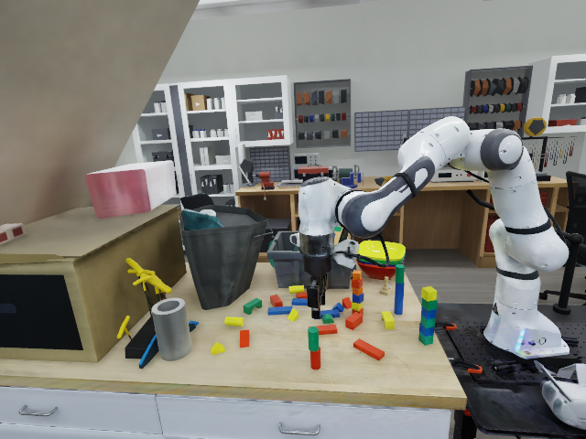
How far does the camera sit from the headset @ (571, 395)? Answer in a sentence. That's 80.2 centimetres.
How far does the camera sit from the drawer @ (68, 404)? Tell me briefly. Roughly 95.4 centimetres.
Along the viewing direction, how far away is the grey hollow cylinder @ (174, 318)? Answer in a sentence. I'd say 93.4 centimetres.
Check if pixel (311, 204) is closer to camera than the dark grey container @ (240, 243). Yep
Distance of pixel (132, 219) from the lens? Tell me briefly. Maybe 125.4 centimetres.
How far does the camera sit from pixel (57, 344)? Answer in a sentence. The depth is 96.6 centimetres.
